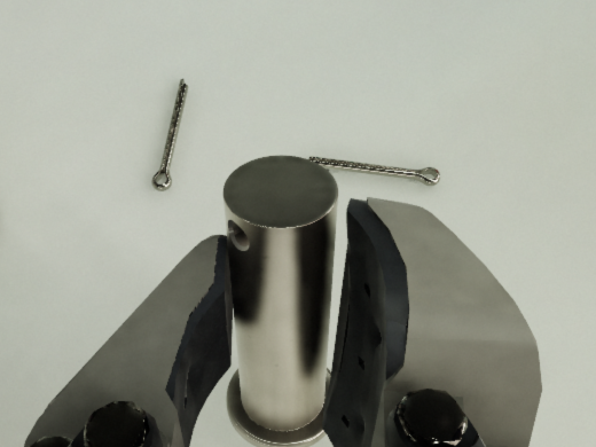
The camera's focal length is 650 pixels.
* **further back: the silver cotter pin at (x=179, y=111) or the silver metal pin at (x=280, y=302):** The silver cotter pin.
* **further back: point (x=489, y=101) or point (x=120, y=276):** Point (x=489, y=101).
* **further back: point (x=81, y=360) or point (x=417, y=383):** Point (x=81, y=360).
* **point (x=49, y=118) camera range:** 10.5 inches.
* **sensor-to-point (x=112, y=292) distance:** 9.1 inches.
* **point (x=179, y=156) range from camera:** 10.2 inches.
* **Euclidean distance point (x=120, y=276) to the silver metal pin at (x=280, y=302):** 5.4 inches.
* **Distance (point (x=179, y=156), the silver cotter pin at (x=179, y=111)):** 0.8 inches.
